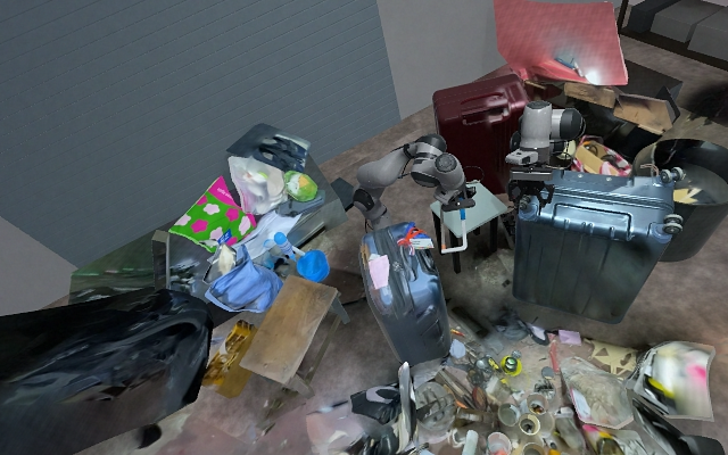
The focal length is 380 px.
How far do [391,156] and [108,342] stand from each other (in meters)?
1.803

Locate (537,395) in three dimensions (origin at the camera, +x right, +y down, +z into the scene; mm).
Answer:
(719, 696, 1592)

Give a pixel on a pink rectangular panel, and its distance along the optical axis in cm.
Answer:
[526, 44], 216.2 cm

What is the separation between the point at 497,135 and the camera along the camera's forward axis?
1945 millimetres

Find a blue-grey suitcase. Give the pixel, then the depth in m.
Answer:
(604, 217), 1.322 m

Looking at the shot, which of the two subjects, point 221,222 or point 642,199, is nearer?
point 642,199

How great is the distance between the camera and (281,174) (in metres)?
2.315

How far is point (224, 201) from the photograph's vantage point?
6.963 ft

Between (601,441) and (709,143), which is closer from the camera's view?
(601,441)

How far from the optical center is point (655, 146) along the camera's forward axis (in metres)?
1.833

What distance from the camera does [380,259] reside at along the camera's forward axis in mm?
1512

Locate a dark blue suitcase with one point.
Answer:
(420, 323)

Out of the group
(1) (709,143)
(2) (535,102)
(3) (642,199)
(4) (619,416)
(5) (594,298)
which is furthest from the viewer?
(1) (709,143)

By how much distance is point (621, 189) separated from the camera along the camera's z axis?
1.361 meters

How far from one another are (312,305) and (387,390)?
0.525 meters

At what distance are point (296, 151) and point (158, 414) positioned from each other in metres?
1.593

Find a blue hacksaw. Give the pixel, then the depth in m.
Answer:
[462,211], 1.536 m

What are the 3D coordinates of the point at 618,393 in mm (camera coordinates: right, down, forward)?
(959, 625, 1449)

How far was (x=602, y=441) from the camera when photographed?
4.686ft

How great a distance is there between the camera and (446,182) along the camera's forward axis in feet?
4.297

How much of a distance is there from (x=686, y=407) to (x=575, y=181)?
857mm
